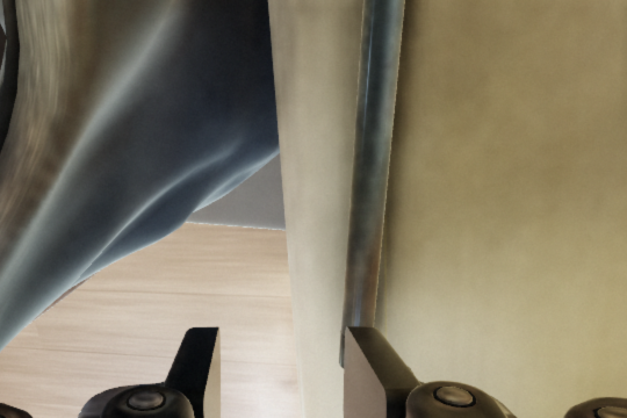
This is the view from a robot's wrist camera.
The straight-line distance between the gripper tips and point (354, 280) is 2.6 centimetres.
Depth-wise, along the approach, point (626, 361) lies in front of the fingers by 1.1 centimetres.
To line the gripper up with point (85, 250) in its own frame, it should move 4.8 centimetres to the left and 2.2 centimetres up.
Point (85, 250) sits 5.7 centimetres from the gripper's fingertips.
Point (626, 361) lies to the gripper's right.
